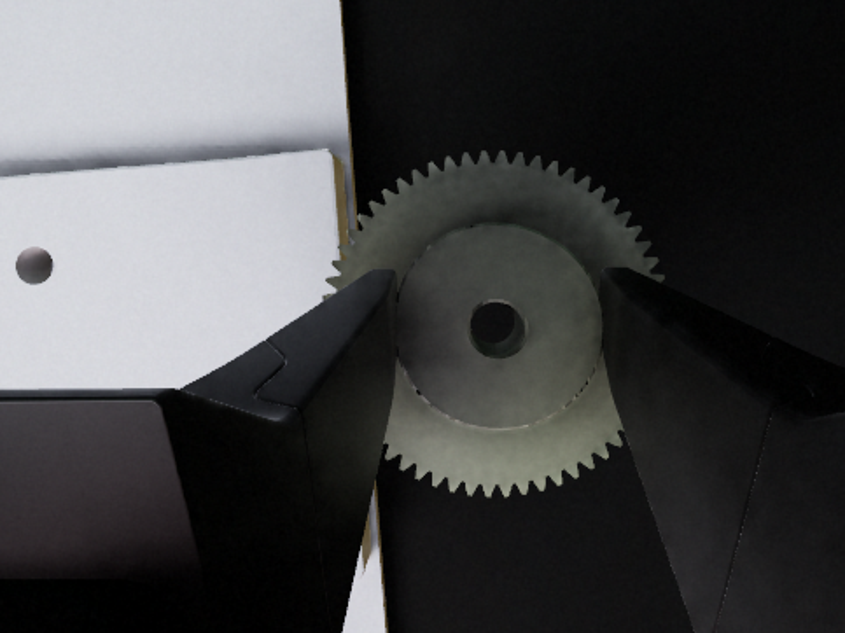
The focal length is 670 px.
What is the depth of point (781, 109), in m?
0.180
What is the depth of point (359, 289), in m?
0.099
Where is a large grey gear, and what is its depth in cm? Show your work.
Position in the image: (553, 371)
Edges: (458, 168), (561, 475)
Size in pixels = √((561 - 458)² + (475 - 168)²) = 324 px
True size ≈ 5.8 cm
Depth = focal length × true size / size in pixels = 670 × 5.8 / 324 = 12.0 cm
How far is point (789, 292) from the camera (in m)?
0.179
